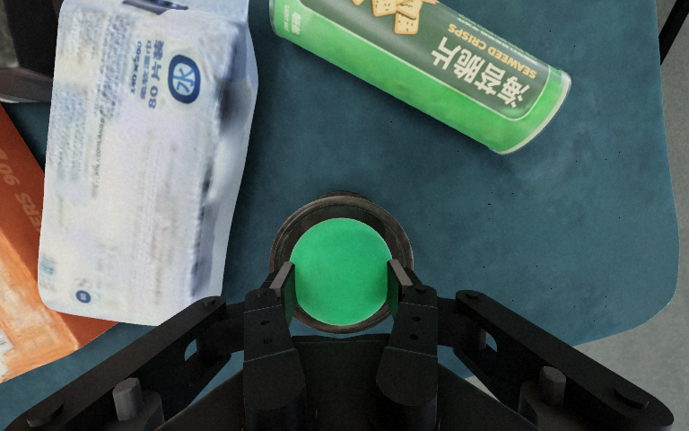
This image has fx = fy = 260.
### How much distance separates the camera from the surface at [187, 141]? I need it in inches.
From the viewpoint of this photo, the surface at [187, 141] is 6.3 inches away.

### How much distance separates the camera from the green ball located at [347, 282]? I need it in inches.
From the viewpoint of this photo, the green ball located at [347, 282] is 5.1 inches away.

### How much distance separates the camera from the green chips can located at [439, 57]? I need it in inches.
From the viewpoint of this photo, the green chips can located at [439, 57] is 6.6 inches away.

